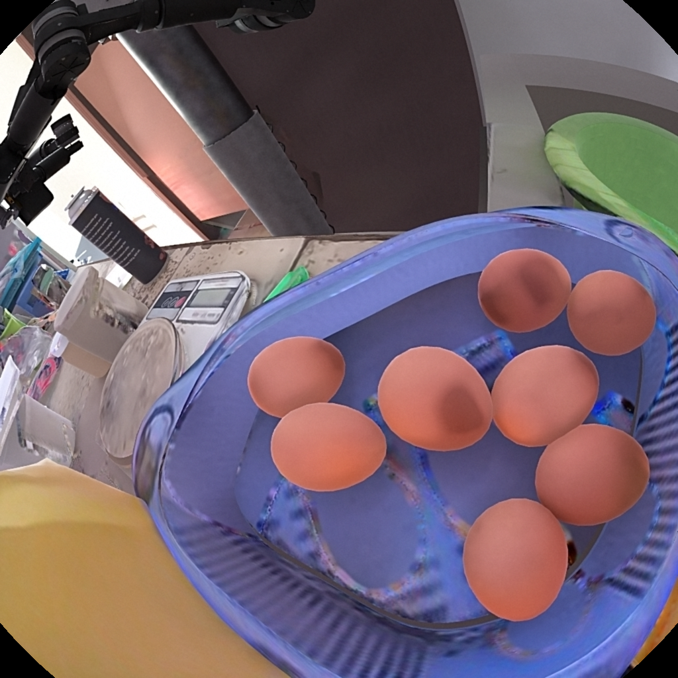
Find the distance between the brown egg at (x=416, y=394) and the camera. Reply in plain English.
4.4 in, roughly.
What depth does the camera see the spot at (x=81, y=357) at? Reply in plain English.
The camera is 11.9 in from the spot at (x=81, y=357).
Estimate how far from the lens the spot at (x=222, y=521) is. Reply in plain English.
About 5.6 in from the camera.
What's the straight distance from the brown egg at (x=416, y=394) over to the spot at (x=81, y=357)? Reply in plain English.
That's roughly 16.4 in.
